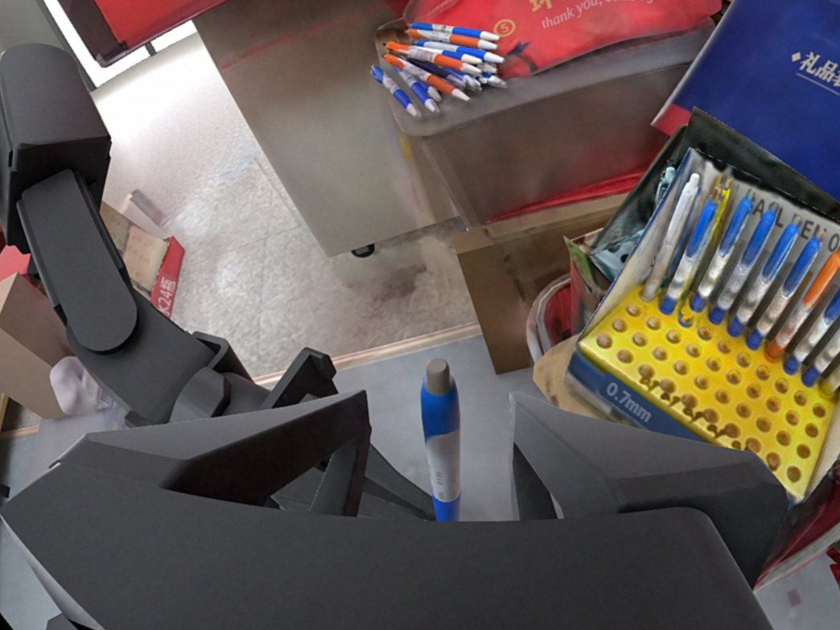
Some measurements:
(1) Does the end effector need a leftward or rightward shift to align with the surface at (800, 437)?
[A] left
[B] right
Solution: B
(2) Move the jaws to point at the blue pen located at (448, 469): how far each way?
[A] 0.2 cm right; 2.5 cm down
[B] 0.2 cm right; 2.5 cm up
Solution: A
(3) Along the approach axis, how far is the blue pen located at (448, 469) ahead of the jaws? Answer in cm.
Solution: 1.0 cm
(4) Going 5.4 cm along the direction the fingers point: short of the surface at (800, 437) still?
[A] Yes
[B] No
Solution: A
(5) Where is the surface at (800, 437) vertically relative to where my hand is pointing, in the wrist camera image?
[A] 9.0 cm down
[B] 9.0 cm up
Solution: A
